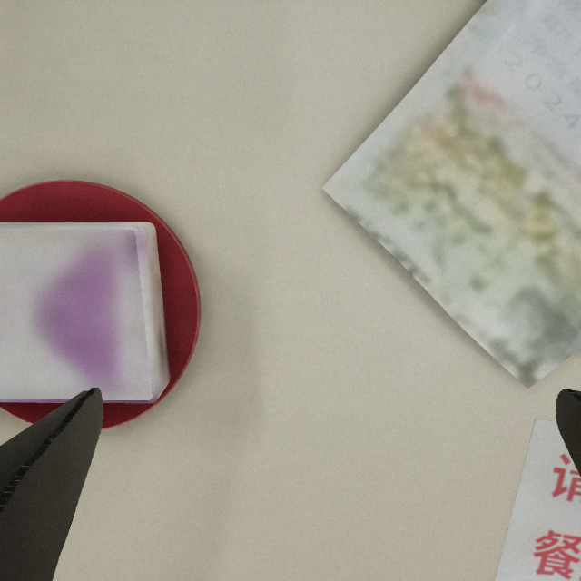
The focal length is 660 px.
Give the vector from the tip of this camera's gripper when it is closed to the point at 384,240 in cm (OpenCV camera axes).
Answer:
(2.5, -3.5, 10.8)

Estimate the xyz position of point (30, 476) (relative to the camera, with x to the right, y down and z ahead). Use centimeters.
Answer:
(-3.2, 2.3, 8.2)

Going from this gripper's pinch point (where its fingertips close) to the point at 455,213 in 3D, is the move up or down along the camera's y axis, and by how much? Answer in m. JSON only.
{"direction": "up", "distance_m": 0.044}

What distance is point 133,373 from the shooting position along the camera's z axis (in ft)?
0.69

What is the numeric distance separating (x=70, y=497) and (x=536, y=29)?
7.83 inches

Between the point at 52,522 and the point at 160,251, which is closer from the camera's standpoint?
the point at 52,522

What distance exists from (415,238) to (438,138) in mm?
34

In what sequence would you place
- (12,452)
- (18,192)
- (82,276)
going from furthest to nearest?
(18,192) > (82,276) > (12,452)

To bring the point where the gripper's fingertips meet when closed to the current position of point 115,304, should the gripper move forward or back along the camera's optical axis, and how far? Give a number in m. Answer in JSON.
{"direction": "forward", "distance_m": 0.088}

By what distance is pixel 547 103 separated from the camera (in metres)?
0.22

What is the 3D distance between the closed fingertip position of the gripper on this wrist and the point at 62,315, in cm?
11.8

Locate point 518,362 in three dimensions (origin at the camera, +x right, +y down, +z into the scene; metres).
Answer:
(0.081, 0.026, 0.234)

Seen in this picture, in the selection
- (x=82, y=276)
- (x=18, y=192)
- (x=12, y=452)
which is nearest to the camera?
(x=12, y=452)

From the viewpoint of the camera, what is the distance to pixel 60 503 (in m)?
0.09

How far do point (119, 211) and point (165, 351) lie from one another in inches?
1.99

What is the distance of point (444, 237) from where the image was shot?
0.23 metres

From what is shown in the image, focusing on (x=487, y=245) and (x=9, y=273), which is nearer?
(x=9, y=273)

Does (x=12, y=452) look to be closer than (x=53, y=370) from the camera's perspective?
Yes

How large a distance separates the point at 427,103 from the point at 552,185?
51 millimetres

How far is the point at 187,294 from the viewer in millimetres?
229

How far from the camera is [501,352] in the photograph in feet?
0.77

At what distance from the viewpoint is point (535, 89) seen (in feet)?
0.71

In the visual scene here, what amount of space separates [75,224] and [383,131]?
0.10 m

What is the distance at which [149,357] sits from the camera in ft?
0.68

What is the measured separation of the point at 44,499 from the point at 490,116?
7.28 inches

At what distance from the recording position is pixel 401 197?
0.22 metres

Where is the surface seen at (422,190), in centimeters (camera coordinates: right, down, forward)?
(4.4, -3.4, 22.2)
